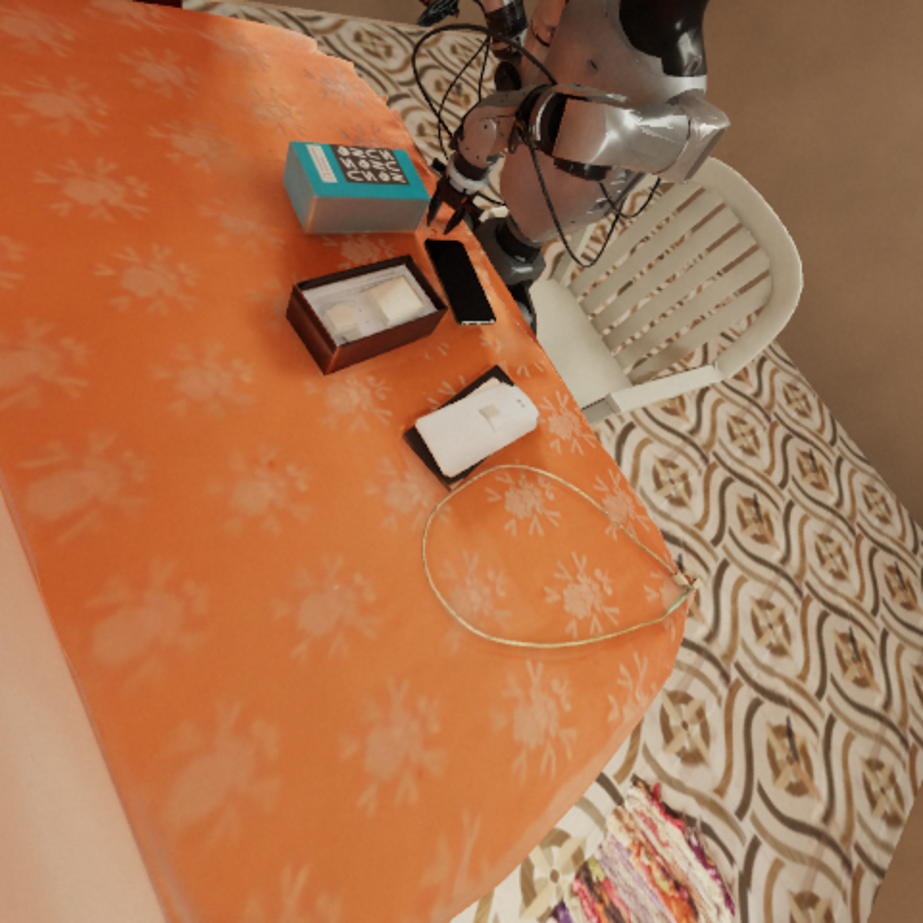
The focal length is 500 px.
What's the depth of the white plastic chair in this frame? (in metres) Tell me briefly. It's roughly 1.30 meters from the lens.
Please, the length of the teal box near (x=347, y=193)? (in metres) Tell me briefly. I make the teal box near (x=347, y=193) about 0.20 meters.
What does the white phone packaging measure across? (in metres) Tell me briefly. Somewhere near 0.08 meters.
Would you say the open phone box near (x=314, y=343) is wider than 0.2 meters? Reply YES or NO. NO
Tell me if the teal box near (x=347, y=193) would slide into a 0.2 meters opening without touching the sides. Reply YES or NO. YES
